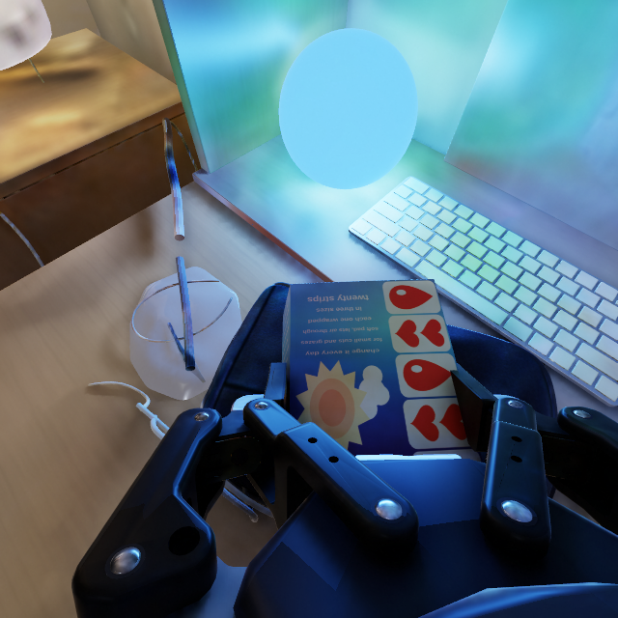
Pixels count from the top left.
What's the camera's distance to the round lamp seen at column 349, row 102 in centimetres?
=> ~29.4 centimeters
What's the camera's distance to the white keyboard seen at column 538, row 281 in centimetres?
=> ~32.8 centimeters
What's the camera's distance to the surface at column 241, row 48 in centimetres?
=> ~35.1 centimeters
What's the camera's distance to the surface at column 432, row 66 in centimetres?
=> ~40.4 centimeters
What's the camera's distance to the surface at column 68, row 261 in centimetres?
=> ~36.0 centimeters
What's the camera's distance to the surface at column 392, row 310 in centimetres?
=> ~16.6 centimeters
